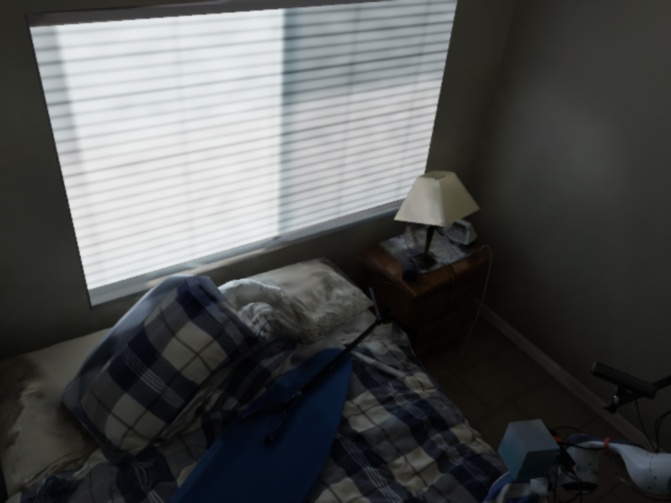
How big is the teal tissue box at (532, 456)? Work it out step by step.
Actual size ≈ 19.2 cm
Endpoints: (513, 422), (544, 477)
Apparent size = sqrt((544 - 513)^2 + (477 - 422)^2) = 63 px
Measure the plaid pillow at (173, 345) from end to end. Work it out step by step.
Actual size ≈ 62.6 cm
Endpoints: (86, 428), (225, 297)
Apparent size = sqrt((225 - 86)^2 + (428 - 297)^2) = 191 px
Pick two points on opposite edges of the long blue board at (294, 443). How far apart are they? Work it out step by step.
Actual size ≈ 34.3 cm
Endpoints: (248, 406), (322, 466)
Apparent size = sqrt((322 - 248)^2 + (466 - 406)^2) = 95 px
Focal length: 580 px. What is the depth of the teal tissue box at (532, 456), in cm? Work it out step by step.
Depth = focal length * actual size / apparent size = 580 * 19.2 / 63 = 176.8 cm
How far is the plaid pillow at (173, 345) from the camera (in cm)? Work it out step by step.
Depth = focal length * actual size / apparent size = 580 * 62.6 / 191 = 190.1 cm
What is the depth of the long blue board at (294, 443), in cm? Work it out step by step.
Depth = focal length * actual size / apparent size = 580 * 34.3 / 95 = 209.4 cm
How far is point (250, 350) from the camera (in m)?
2.140
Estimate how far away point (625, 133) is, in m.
2.560
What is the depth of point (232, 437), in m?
1.954
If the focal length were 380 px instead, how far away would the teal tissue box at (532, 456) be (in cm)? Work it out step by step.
Depth = focal length * actual size / apparent size = 380 * 19.2 / 63 = 115.8 cm
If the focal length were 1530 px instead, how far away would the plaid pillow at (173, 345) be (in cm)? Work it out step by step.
Depth = focal length * actual size / apparent size = 1530 * 62.6 / 191 = 501.5 cm
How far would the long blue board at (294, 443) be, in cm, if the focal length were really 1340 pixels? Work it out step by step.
Depth = focal length * actual size / apparent size = 1340 * 34.3 / 95 = 483.8 cm
